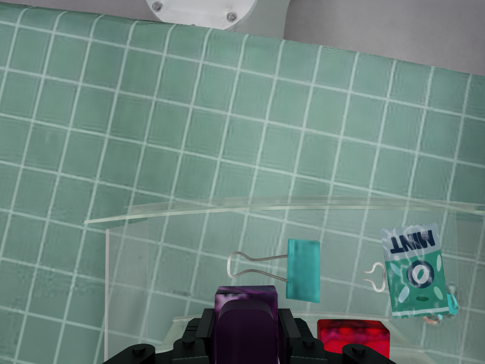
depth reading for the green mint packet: 19.2 cm
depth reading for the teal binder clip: 19.2 cm
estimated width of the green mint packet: 3.3 cm
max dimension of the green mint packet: 5.2 cm
